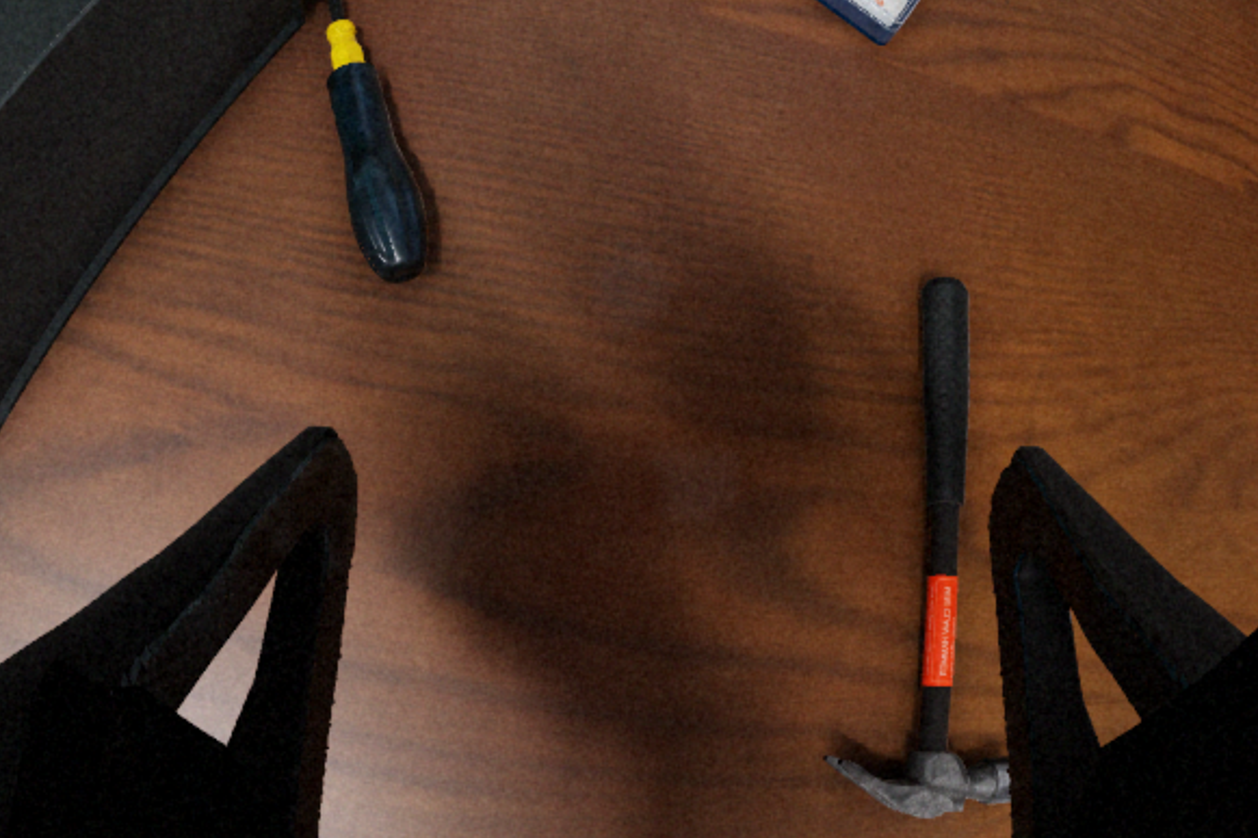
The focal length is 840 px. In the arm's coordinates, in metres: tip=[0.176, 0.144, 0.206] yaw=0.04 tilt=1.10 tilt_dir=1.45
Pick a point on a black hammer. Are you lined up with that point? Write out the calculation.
Black hammer: at (936, 767)
Where the gripper would land if lowered vertically: (547, 550)
Gap right in the picture ≈ 0.116 m
Gap up in the picture ≈ -0.069 m
Picture right, in the arm's axes = (cos(yaw), sin(yaw)) = (cos(0.04), sin(0.04)) = (0.999, 0.040)
Picture up, in the arm's axes = (-sin(yaw), cos(yaw)) = (-0.040, 0.999)
Move = gap right × picture right + gap up × picture up = 0.116 × (0.999, 0.040) + (-0.069) × (-0.040, 0.999) = (0.119, -0.064) m
Goal = tip + move = (0.176, 0.144) + (0.119, -0.064) = (0.295, 0.080) m
Length of the move = √(0.119² + (-0.064)²) = 0.135 m
Lined up (within 0.02 m)? 0.135 ≥ 0.02, so no
